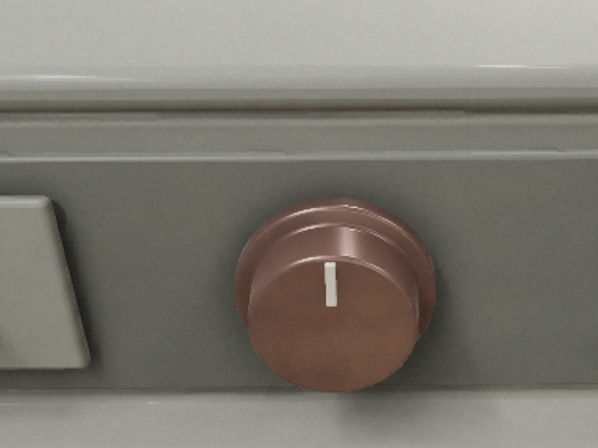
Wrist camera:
Prompt: Give me the range from the camera to pixel (153,59). [centimeters] No need to be exact. Leave out the unit.
Response: 15

Prompt: Give me the range from the camera to the washing machine dial located at (322,259). [centimeters] No need to be exact. Leave out the unit.
Response: 14

Prompt: Give me the range from the camera to pixel (345,123). [centimeters] No need to be exact. Leave out the unit.
Response: 15

Prompt: Give me the range from the camera to pixel (310,212). [centimeters] No need to be exact. Leave out the unit.
Response: 15

Prompt: Give me the range from the camera to pixel (215,301). [centimeters] No need to be exact. Leave out the unit.
Response: 17

Prompt: Give me the range from the camera to pixel (509,391). [centimeters] No need to be exact. Leave out the unit.
Response: 18

Prompt: Determine the distance from pixel (310,212) to pixel (143,394). [centimeters] No need to be exact. Leave out the unit.
Response: 8

